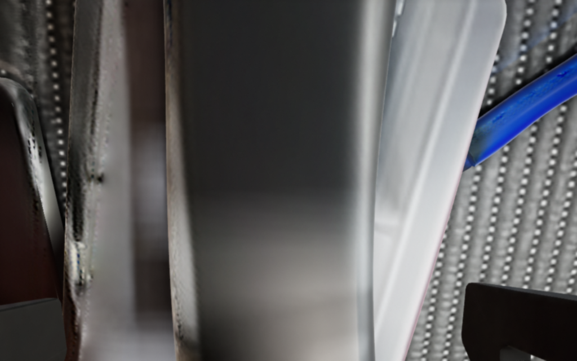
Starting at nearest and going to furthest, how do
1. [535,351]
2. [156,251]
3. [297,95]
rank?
1. [535,351]
2. [297,95]
3. [156,251]

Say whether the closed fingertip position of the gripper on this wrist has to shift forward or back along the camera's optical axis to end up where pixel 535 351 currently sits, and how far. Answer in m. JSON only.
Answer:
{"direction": "back", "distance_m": 0.023}

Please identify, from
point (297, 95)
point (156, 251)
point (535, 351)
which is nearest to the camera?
point (535, 351)

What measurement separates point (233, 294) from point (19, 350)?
4.2 centimetres

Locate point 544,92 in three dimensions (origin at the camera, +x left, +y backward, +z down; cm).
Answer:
(-8.7, -12.7, -3.0)

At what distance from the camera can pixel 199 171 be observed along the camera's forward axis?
0.281ft

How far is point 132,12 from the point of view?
3.88 inches

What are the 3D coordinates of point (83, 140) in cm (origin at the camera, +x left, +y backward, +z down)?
(5.8, -10.6, -1.1)

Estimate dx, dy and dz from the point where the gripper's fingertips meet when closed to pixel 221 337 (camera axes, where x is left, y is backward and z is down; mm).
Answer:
(11, -9, 8)

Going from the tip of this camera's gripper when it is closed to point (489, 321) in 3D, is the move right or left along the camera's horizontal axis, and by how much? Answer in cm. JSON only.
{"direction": "right", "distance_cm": 4.4}

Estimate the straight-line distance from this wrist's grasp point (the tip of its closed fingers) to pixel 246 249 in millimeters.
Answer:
16

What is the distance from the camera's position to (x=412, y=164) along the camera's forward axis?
10.7cm

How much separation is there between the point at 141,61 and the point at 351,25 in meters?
0.06

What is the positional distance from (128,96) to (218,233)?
0.157 ft

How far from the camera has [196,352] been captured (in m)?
0.09

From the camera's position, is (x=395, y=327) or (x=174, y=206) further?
(x=395, y=327)

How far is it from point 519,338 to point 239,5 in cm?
8.2

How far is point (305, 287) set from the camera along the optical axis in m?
0.09

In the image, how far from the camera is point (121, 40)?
100 millimetres

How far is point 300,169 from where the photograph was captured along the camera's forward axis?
8.7 centimetres

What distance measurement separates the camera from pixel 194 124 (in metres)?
0.08

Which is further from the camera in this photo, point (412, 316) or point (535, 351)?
point (412, 316)

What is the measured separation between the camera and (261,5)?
79 millimetres

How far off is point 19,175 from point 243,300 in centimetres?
9.8

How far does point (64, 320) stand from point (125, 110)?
7.2cm

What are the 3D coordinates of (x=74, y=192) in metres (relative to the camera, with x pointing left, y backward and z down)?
(0.063, -0.110, 0.003)

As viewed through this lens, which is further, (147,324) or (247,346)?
(147,324)
